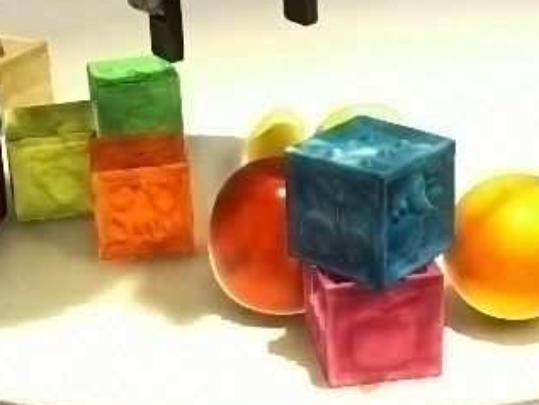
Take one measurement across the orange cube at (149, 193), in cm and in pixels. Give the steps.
Real size ≈ 5.3 cm
Edge pixels: (93, 199), (191, 189)
Apparent size = √((191 - 93)² + (199 - 189)²) = 99 px
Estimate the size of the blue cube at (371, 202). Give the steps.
Real size ≈ 7.6 cm
Edge pixels: (285, 202), (455, 202)
Apparent size = 455 - 285 = 170 px
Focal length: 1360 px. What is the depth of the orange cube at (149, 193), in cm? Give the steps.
Depth = focal length × real size / apparent size = 1360 × 5.3 / 99 = 72.8 cm
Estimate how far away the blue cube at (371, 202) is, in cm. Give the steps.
Depth = focal length × real size / apparent size = 1360 × 7.6 / 170 = 60.8 cm
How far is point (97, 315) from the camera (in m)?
0.692
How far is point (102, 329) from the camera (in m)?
0.679
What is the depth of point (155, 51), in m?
0.681
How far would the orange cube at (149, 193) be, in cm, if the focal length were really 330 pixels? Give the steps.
Depth = focal length × real size / apparent size = 330 × 5.3 / 99 = 17.7 cm
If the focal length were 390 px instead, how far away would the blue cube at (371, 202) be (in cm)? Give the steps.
Depth = focal length × real size / apparent size = 390 × 7.6 / 170 = 17.4 cm
